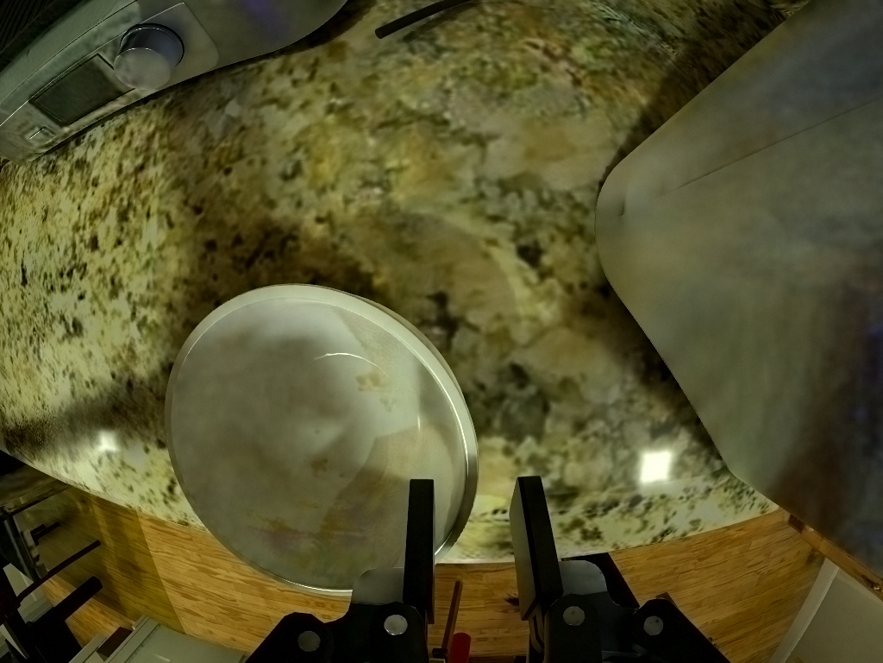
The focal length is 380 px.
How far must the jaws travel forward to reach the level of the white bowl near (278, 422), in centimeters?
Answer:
The along-axis distance from the fingertips to the white bowl near (278, 422) works out to 4.6 cm.
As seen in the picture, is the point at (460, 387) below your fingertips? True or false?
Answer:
False.
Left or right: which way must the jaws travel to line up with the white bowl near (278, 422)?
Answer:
To bring the tool in line with the white bowl near (278, 422), nudge it left.
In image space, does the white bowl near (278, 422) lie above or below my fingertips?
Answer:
In the image, the white bowl near (278, 422) is above the fingertips.
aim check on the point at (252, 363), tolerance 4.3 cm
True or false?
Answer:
False.
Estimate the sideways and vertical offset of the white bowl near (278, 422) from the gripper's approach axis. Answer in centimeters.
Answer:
To center the white bowl near (278, 422) on the tool axis, the gripper moves 8.2 cm to the left and 1.6 cm down.
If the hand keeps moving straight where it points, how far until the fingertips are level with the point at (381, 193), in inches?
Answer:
Along the gripper's pointing direction, the point at (381, 193) lies ahead of the fingertips by 3.8 in.
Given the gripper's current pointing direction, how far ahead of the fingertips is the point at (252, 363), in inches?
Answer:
The along-axis distance from the fingertips to the point at (252, 363) works out to 1.9 in.
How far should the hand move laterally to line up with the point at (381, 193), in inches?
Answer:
The side-to-side move that centers the gripper on the point at (381, 193) is 1.4 in to the left.
